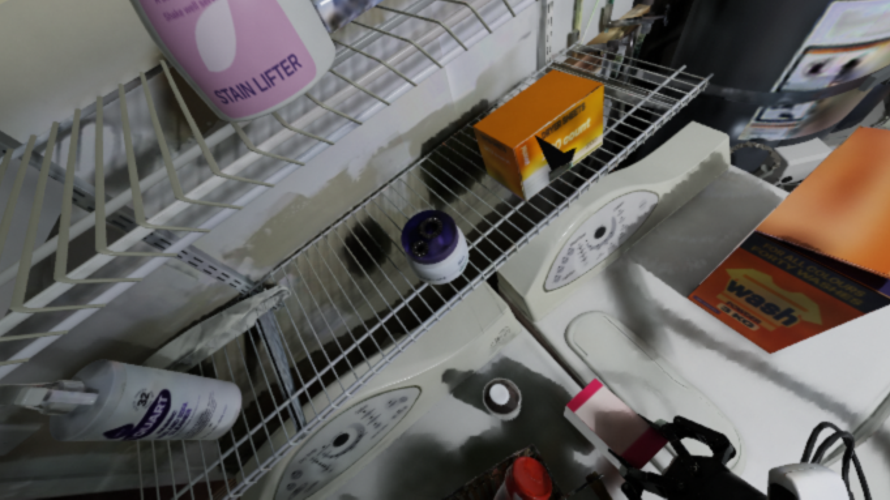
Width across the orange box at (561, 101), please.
approx. 15.8 centimetres

